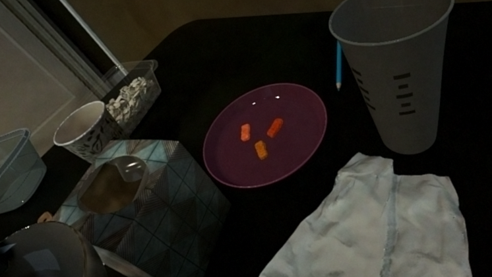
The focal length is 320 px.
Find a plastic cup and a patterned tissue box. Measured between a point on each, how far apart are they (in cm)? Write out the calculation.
Plastic cup: at (403, 37), depth ~ 23.6 cm
Patterned tissue box: at (169, 236), depth ~ 31.0 cm
Offset in the image plane ~ 26.4 cm
Depth offset = 31.0 - 23.6 = 7.4 cm
Total distance = sqrt(offset in the image plane**2 + depth offset**2) = sqrt(26.4**2 + 7.4**2) = 27.4 cm
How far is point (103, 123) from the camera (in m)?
0.478
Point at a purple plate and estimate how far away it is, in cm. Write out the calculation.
Pixel: (284, 154)
Opposite edges: (205, 165), (325, 106)
Size in the image = sqrt((325 - 205)**2 + (165 - 106)**2) = 134 px
True size ~ 18.8 cm
Depth = focal length * true size / size in the image = 320 * 18.8 / 134 = 44.9 cm
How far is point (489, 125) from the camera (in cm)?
34.6
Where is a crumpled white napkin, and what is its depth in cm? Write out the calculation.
Pixel: (392, 256)
Opposite edges: (277, 252), (468, 252)
Size in the image = 468 - 277 = 191 px
True size ~ 16.8 cm
Depth = focal length * true size / size in the image = 320 * 16.8 / 191 = 28.1 cm
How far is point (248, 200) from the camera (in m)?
0.401
